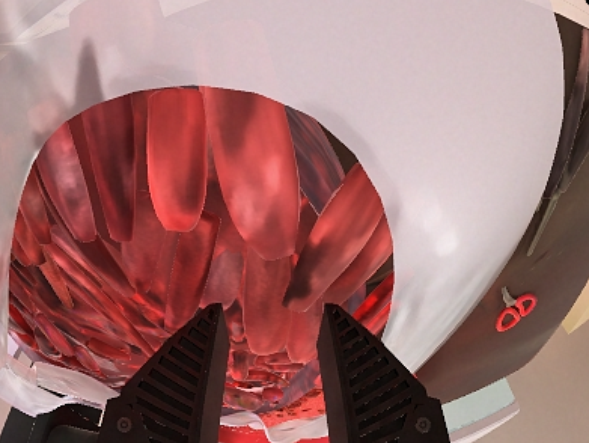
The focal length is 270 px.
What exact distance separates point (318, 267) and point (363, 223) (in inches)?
0.76

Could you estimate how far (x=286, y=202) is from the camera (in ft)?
0.227

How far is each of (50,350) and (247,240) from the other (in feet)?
0.616

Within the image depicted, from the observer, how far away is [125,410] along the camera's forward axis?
49 mm

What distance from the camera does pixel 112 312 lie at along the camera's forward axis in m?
0.096

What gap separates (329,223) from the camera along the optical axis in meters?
0.073

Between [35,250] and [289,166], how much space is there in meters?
0.107

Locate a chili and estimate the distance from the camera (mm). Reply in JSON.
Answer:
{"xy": [246, 401], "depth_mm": 163}

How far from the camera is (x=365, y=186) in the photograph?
0.230ft

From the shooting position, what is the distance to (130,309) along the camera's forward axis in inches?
4.46

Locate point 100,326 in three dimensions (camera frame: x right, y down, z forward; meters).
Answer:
(-0.114, 0.061, 0.120)

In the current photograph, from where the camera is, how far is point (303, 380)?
16.4cm

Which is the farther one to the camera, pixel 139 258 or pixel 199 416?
pixel 139 258

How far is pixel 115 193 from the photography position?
0.066 m

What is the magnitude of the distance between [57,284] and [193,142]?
105mm

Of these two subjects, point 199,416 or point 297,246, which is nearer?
point 199,416

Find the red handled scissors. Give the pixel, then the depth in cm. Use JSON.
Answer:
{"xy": [506, 302], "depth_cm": 33.3}

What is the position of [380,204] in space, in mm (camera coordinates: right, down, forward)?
(24, -5, 73)
